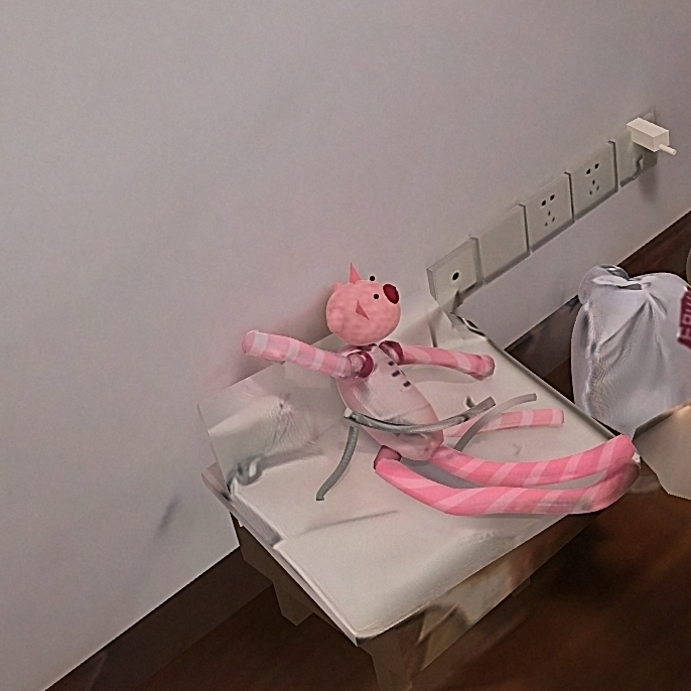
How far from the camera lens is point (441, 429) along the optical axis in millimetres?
2202

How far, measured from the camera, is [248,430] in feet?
7.273

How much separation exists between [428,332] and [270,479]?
0.315 meters

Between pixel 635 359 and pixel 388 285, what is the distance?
1.268 feet

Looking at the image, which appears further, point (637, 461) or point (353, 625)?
point (637, 461)

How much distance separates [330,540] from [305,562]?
4.5cm

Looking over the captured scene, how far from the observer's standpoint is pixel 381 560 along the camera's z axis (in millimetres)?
2138

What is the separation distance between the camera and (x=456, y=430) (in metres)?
2.278

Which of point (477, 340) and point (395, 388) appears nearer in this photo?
point (395, 388)

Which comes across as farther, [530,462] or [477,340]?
[477,340]

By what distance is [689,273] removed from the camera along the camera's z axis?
2.624m

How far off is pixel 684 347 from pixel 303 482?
1.849 feet

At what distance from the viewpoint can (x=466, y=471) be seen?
2.208 meters

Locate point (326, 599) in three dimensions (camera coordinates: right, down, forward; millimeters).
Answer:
(-22, 299, 2098)

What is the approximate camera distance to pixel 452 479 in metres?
2.226

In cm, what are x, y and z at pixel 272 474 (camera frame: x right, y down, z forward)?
(-9.1, 16.1, 223.0)

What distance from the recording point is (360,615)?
6.831ft
